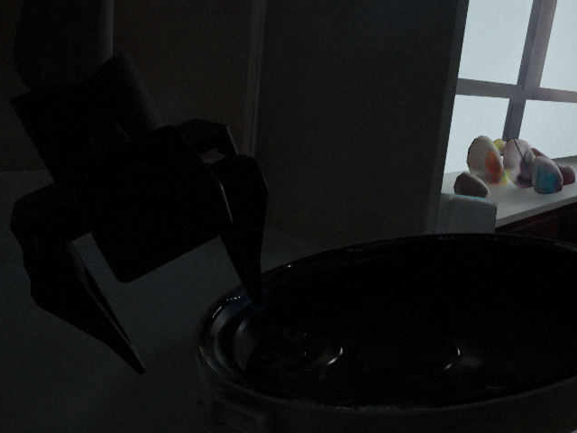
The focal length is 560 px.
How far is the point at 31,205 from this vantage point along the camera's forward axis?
25.0 cm

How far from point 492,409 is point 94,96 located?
0.20 meters

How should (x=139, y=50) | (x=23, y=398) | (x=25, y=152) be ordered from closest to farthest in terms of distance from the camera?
(x=23, y=398) → (x=25, y=152) → (x=139, y=50)

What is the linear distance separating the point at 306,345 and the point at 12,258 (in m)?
0.37

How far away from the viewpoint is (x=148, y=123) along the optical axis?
9.62 inches

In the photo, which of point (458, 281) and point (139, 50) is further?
point (139, 50)

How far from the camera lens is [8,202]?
0.57 meters

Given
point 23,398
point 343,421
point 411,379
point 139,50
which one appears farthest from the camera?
point 139,50

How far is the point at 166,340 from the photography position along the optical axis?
1.482 feet

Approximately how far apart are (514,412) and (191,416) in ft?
0.69

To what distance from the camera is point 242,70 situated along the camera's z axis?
81.5 cm

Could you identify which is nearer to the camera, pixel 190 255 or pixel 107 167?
pixel 107 167

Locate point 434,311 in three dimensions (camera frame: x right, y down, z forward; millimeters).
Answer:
(106, 69, 409)

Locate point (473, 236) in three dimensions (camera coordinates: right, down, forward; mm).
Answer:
(144, 16, 440)

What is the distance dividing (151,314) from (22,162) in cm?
25.5

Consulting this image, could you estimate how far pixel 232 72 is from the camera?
2.627ft

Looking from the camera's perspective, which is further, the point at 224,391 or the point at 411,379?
the point at 411,379

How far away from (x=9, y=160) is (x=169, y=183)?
508mm

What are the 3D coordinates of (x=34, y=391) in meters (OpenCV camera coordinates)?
(-0.169, 0.116, 0.366)

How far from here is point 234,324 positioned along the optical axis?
378 mm

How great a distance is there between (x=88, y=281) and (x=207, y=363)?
7.7cm

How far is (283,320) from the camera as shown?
424mm

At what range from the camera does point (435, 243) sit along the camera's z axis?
1.497 feet
